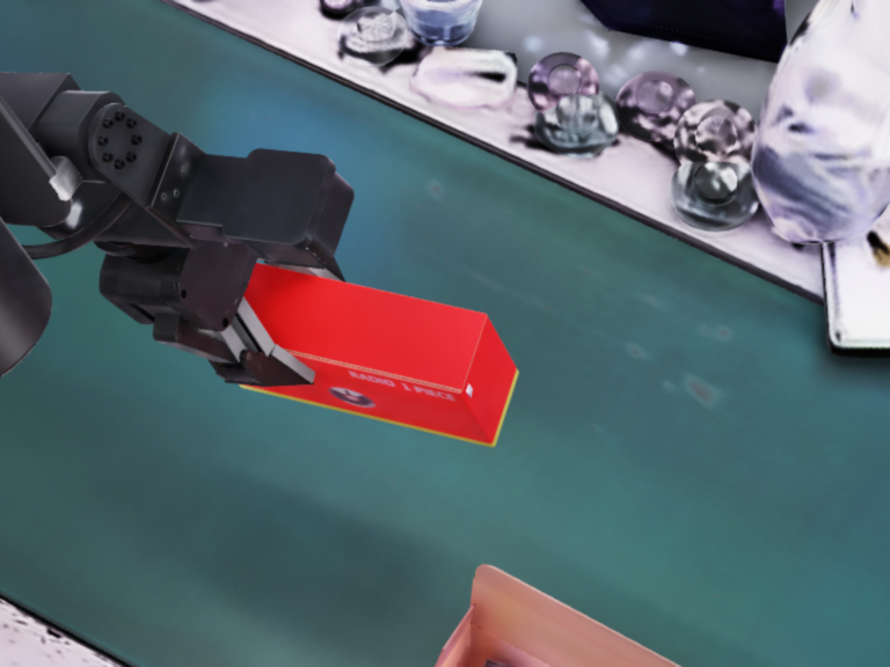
Question: 0.06 m wide hole, the clear round knob at pixel column 366, row 48 pass or not
(yes/no)
Answer: Yes

Question: Does a 0.04 m opening suffice to grasp the white rounded block across its width? (yes/no)
Answer: No

